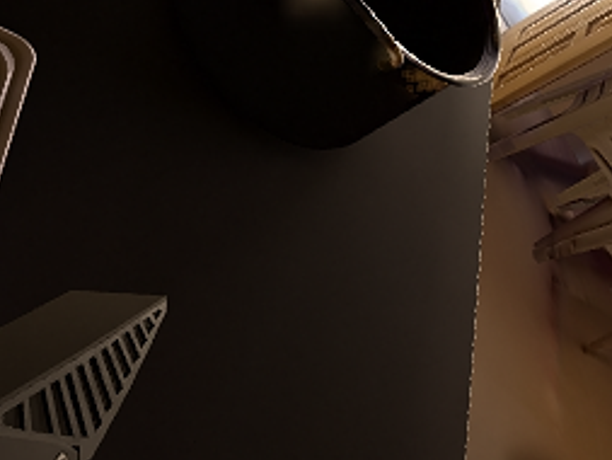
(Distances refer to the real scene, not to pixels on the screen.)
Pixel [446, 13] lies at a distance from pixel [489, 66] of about 116 millimetres.
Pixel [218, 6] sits 542 millimetres from the camera.
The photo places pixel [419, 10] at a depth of 697 millimetres.
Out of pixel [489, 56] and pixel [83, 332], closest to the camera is pixel [83, 332].
